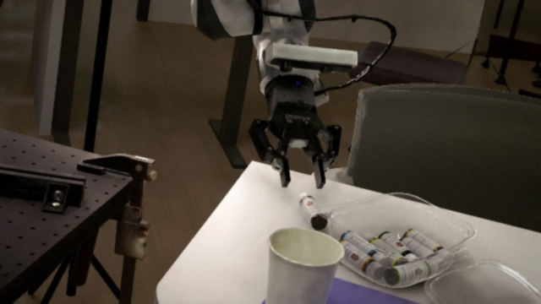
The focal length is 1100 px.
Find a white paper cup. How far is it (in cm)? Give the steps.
Location: (312, 257)
Edges: (268, 265), (337, 267)
Size in the image = √((337 − 268)² + (267 − 265)²) = 69 px
Actual size ≈ 7.7 cm
Depth = focal length × actual size ÷ size in the image = 1100 × 7.7 ÷ 69 = 122.8 cm
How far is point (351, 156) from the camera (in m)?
1.869
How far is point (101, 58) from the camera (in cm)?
226.6
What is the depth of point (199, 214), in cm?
327.3
